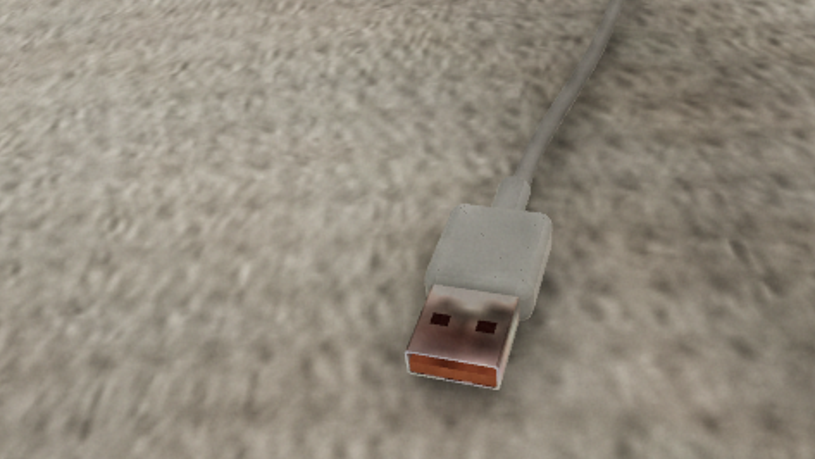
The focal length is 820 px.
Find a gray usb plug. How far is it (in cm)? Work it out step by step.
Pixel: (490, 278)
Edges: (429, 265), (537, 295)
Size in the image = √((537 − 429)² + (295 − 265)²) = 112 px
Real size ≈ 1.5 cm
Distance from the camera = focal length × real size / size in the image = 820 × 1.5 / 112 = 11.0 cm
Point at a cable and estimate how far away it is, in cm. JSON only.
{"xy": [540, 145], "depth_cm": 13.4}
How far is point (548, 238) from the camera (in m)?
0.12
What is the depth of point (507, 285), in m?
0.11
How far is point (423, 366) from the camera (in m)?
0.10
